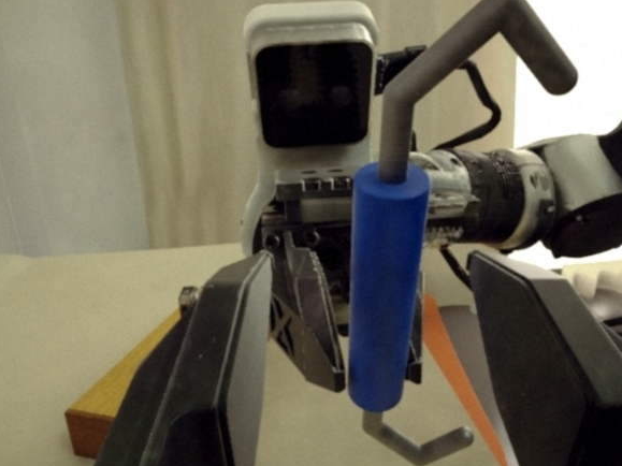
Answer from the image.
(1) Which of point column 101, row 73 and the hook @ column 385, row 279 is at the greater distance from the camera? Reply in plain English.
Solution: Depth comparison of point column 101, row 73 and the hook @ column 385, row 279: the farther is point column 101, row 73.
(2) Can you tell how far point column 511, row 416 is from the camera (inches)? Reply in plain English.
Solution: From the viewpoint of this photo, point column 511, row 416 is 3.2 in away.
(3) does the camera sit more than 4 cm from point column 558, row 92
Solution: yep
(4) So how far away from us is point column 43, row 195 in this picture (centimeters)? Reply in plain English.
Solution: Seen from the camera, point column 43, row 195 lies at a depth of 167.4 cm.
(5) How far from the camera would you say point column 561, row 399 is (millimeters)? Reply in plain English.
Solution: Point column 561, row 399 sits 64 mm from the camera.
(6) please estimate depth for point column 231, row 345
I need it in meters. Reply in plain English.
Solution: The distance from the camera to point column 231, row 345 is 0.068 m.
